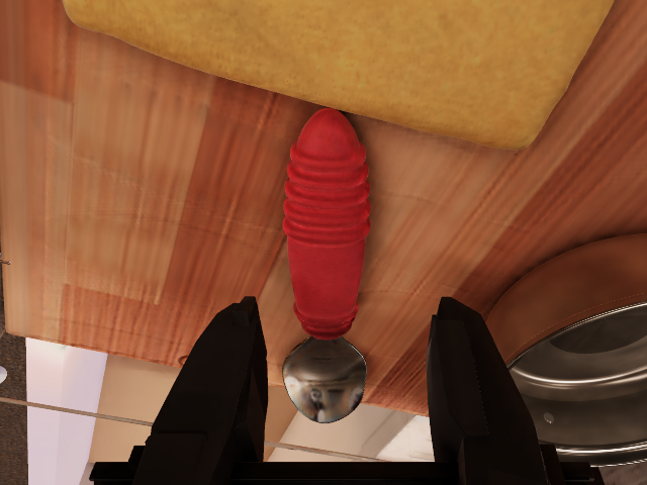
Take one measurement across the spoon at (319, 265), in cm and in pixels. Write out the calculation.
Physical size ≈ 2.0 cm
Opposite edges: (289, 265), (362, 265)
Size in the image = 362 − 289 = 73 px
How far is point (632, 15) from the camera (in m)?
0.111
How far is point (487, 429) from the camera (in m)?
0.097
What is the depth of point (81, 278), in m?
0.162
